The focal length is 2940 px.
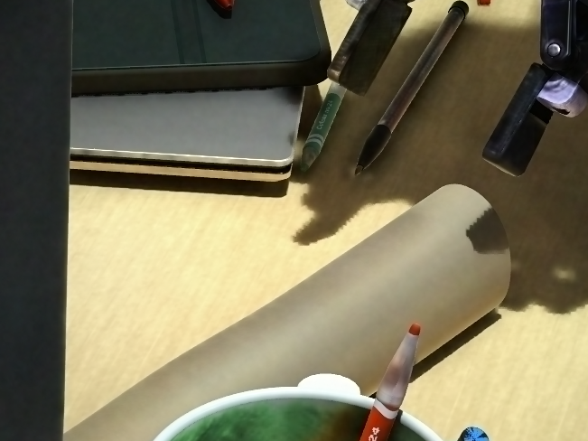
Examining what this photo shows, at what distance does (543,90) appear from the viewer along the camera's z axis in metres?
1.023

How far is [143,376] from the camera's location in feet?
3.442

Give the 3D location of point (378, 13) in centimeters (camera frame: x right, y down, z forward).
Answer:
(3.1, -7.5, 106.5)

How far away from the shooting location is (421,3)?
4.226 feet

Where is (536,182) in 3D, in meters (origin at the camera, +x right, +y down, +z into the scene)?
(0.096, -0.015, 1.165)

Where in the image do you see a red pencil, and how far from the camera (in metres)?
[375, 437], 0.776 metres

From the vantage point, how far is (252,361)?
981 mm

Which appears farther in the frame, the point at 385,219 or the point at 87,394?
the point at 385,219

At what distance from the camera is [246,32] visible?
1.199m

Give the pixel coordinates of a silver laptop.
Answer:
(247, 118)

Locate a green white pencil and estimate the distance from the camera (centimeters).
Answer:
(311, 143), 117.3 centimeters

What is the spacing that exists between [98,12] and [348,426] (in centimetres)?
45.4

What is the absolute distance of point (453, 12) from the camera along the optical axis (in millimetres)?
1265

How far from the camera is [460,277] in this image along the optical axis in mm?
1047

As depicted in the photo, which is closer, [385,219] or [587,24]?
[587,24]

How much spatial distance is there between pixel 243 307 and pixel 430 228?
8.3 cm

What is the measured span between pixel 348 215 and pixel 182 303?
88mm

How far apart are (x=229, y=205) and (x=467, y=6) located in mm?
183

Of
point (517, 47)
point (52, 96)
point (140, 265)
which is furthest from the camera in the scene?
point (517, 47)

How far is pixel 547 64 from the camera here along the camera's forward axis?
40.15 inches
